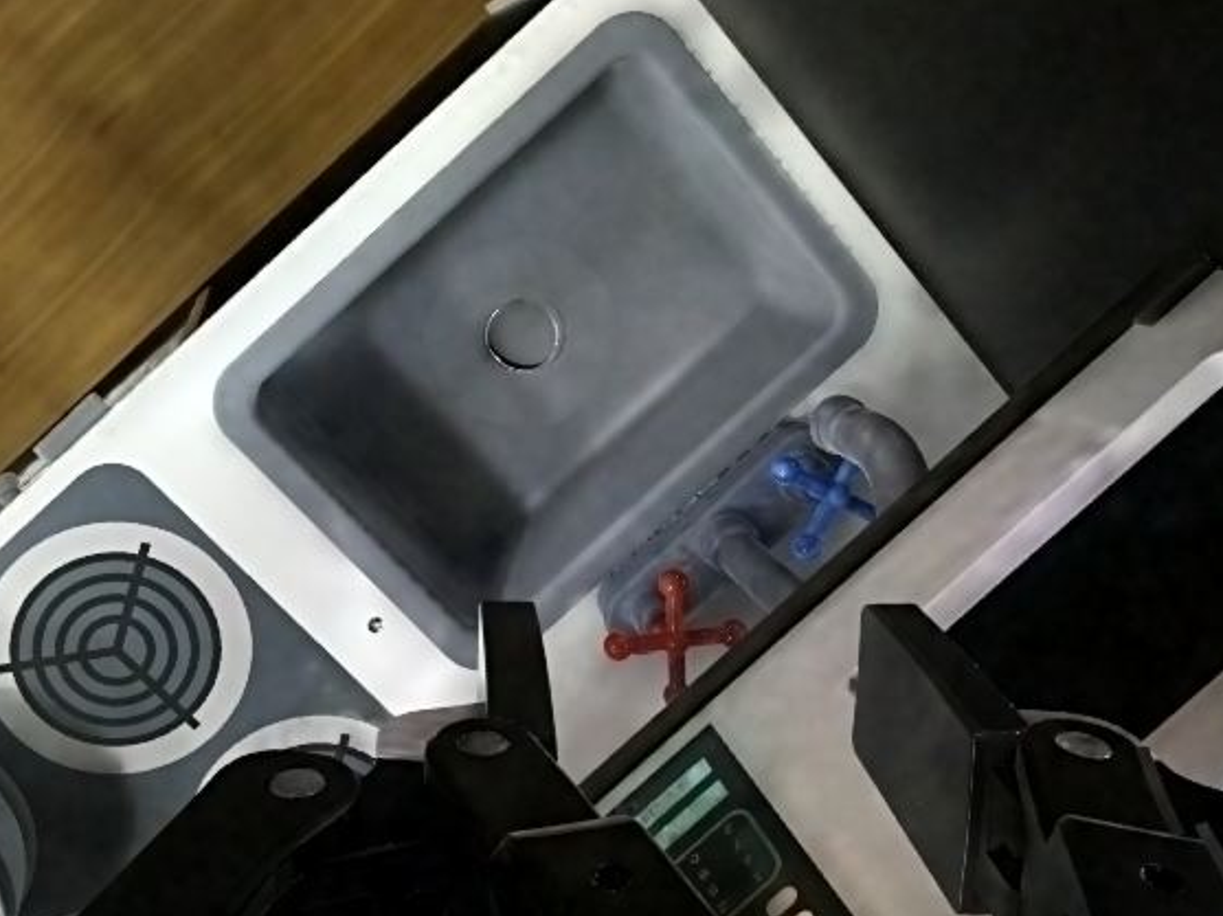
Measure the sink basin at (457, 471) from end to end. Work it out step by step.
Actual size ≈ 25.4 cm
Opposite edges: (336, 546), (768, 151)
Size in the image = √((768 − 336)² + (546 − 151)²) = 585 px
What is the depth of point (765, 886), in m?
0.29
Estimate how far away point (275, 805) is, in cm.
11.2
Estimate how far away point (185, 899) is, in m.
0.10
